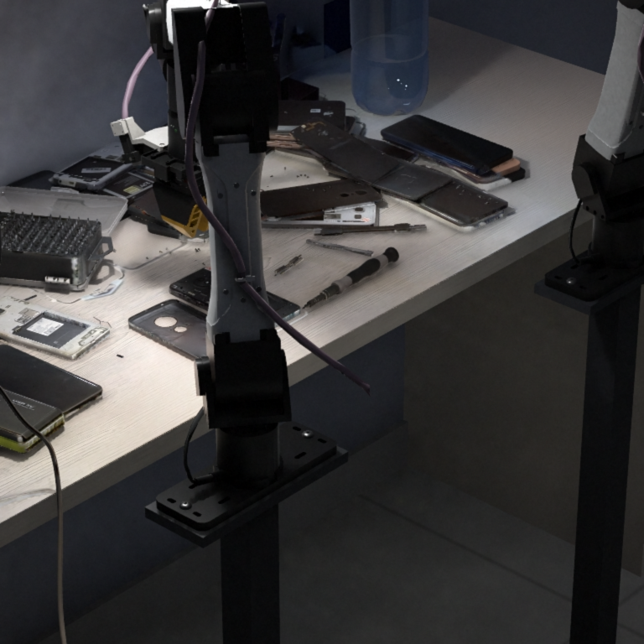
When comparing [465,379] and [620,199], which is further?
[465,379]

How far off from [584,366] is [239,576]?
113.4 cm

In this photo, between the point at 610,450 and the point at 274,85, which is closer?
the point at 274,85

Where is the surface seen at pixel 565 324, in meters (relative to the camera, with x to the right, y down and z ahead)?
(0.348, 0.003, 3.464)

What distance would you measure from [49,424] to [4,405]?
55mm

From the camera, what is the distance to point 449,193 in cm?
294.2

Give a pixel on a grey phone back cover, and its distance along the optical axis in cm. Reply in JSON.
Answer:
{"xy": [194, 322], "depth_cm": 269.0}

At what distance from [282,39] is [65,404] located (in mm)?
779

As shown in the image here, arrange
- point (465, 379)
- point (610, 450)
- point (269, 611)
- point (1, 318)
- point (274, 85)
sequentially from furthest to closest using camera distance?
1. point (465, 379)
2. point (610, 450)
3. point (1, 318)
4. point (269, 611)
5. point (274, 85)

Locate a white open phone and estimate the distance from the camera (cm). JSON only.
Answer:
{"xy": [68, 335], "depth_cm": 266.2}

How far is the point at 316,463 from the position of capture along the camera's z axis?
7.987 feet

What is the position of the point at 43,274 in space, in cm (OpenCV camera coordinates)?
(-31.7, -5.4, 275.2)

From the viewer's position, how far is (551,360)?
11.517 ft

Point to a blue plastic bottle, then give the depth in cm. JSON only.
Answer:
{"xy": [402, 36], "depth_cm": 310.2}

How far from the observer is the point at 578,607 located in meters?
3.046

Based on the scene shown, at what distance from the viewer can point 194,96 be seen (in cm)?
227.3

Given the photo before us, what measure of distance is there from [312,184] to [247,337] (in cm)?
65.7

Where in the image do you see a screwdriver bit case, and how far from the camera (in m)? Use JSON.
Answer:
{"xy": [69, 228], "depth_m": 2.802}

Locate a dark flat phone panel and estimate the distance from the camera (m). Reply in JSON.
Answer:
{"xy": [327, 145], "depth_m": 3.016}

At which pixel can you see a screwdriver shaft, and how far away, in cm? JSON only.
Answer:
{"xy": [333, 232], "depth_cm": 286.9}

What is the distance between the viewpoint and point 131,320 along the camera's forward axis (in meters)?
2.690

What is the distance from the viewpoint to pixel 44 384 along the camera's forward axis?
255.6cm

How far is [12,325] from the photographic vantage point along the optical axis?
2671mm
